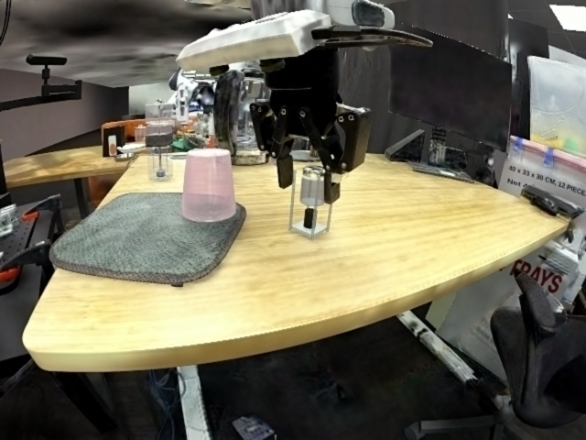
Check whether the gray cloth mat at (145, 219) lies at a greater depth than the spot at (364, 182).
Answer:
No
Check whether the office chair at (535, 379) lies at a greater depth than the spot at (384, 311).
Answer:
Yes
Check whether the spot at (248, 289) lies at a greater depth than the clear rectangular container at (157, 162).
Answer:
No
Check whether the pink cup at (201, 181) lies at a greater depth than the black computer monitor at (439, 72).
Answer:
No
